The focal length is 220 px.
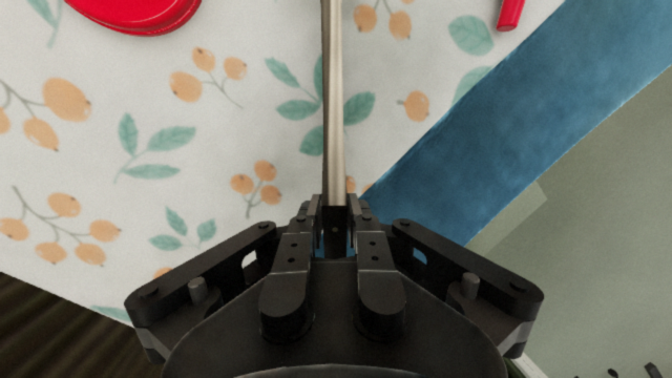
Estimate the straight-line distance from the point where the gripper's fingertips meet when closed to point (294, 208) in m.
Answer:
0.06

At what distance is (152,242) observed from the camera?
0.19 m

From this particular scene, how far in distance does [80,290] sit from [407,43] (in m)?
0.35

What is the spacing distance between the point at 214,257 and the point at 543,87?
30.2 centimetres

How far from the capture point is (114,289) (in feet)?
0.64

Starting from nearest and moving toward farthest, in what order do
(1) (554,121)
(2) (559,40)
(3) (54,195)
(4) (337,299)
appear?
(4) (337,299)
(3) (54,195)
(2) (559,40)
(1) (554,121)

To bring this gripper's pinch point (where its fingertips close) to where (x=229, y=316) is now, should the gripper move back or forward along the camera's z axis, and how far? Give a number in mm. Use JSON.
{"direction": "back", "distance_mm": 91}

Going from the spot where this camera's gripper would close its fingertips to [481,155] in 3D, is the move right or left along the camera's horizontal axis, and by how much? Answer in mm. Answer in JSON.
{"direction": "right", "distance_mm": 148}

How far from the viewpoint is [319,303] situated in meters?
0.07

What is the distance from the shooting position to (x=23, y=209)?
0.17m

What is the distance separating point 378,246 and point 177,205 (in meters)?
0.18

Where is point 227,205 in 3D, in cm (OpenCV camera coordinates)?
(-9.6, 1.4, 19.0)

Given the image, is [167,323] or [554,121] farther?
[554,121]

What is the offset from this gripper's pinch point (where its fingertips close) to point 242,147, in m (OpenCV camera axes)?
(-0.077, -0.049, 0.026)

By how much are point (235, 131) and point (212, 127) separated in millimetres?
17

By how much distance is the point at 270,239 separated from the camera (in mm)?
105

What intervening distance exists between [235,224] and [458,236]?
0.24m

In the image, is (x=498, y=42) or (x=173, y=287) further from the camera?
(x=498, y=42)

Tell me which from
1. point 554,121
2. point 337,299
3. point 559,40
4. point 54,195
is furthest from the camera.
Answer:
point 554,121

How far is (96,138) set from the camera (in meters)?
0.16

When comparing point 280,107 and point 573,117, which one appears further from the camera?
point 573,117

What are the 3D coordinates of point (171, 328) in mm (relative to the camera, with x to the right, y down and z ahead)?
(-50, 42, 65)

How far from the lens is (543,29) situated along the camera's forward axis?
19.1 cm

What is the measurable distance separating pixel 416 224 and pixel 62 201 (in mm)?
260

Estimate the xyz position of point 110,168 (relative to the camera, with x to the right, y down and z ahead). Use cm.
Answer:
(-17.4, -1.6, 16.7)

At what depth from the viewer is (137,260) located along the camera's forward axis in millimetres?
191

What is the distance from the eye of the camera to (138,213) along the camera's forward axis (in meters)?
0.18
